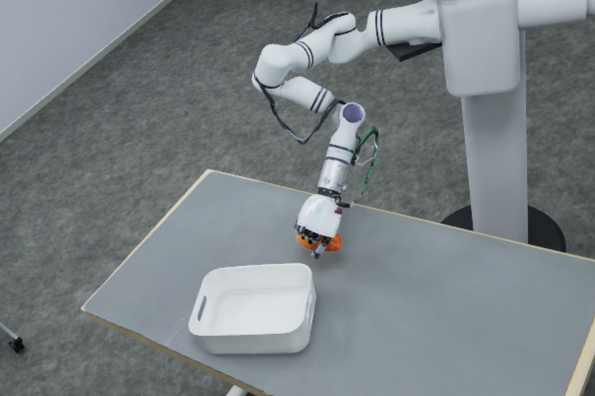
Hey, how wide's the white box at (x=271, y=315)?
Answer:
0.29 m
